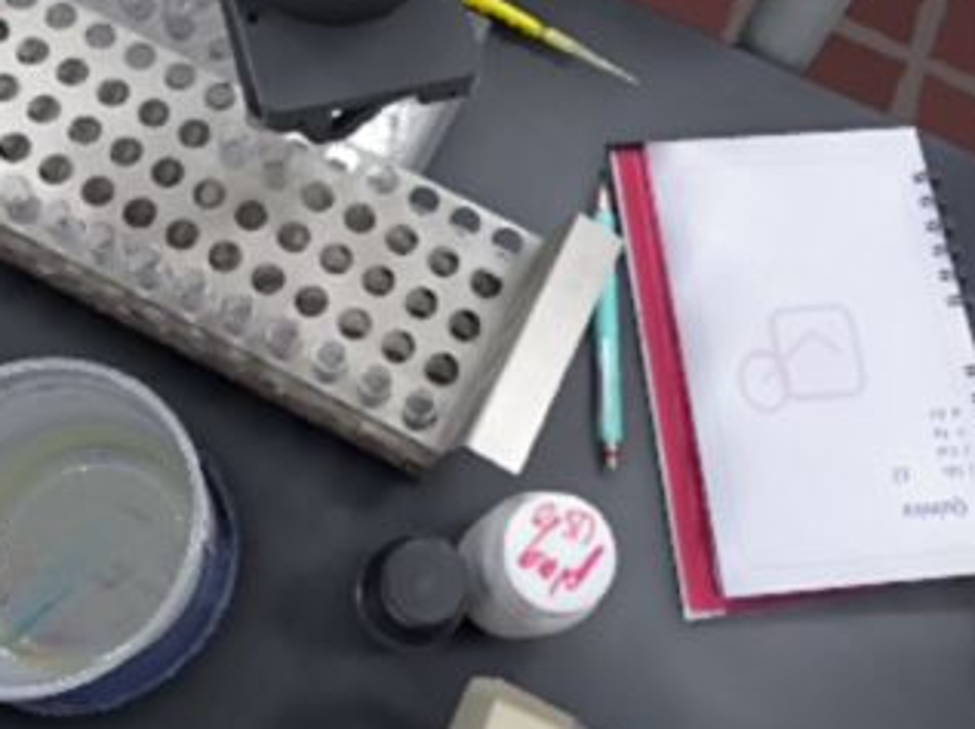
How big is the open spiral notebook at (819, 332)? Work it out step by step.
Physical size ~ 20.5 cm
Edges: (787, 135), (861, 590)
Apparent size = sqrt((861 - 787)**2 + (590 - 135)**2) = 461 px
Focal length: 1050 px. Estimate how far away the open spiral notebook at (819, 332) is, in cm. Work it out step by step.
Distance from the camera = focal length * physical size / apparent size = 1050 * 20.5 / 461 = 46.7 cm
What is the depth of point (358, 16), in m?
0.296
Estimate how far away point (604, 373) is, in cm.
45.1
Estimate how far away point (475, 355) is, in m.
0.394
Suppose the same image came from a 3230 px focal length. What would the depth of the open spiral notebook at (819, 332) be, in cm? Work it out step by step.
Distance from the camera = focal length * physical size / apparent size = 3230 * 20.5 / 461 = 143.6 cm
